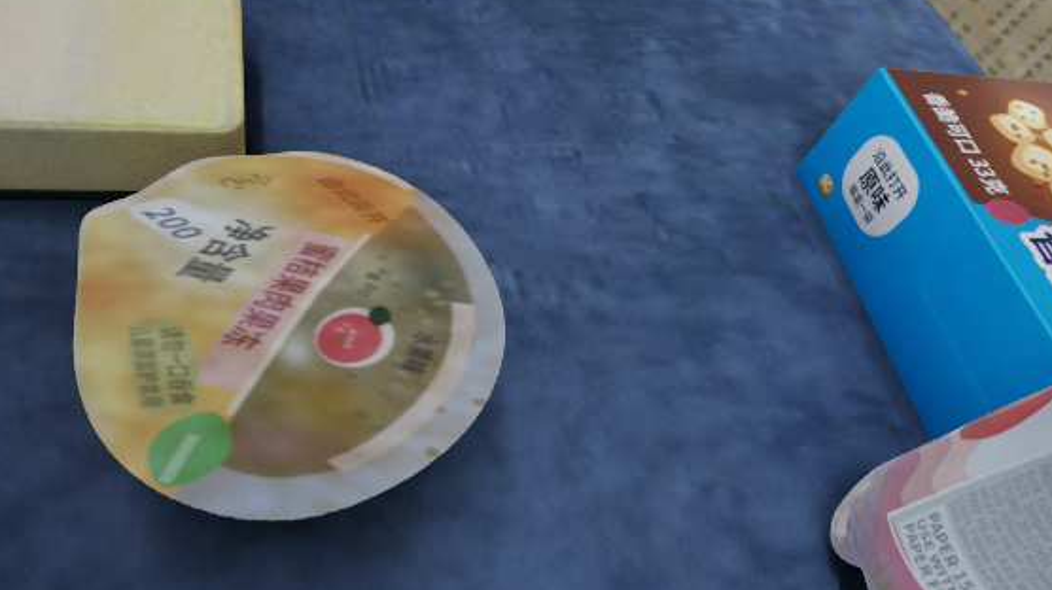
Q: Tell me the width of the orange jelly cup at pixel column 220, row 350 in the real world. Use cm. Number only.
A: 9.7
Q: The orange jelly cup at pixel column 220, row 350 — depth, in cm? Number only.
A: 16.9
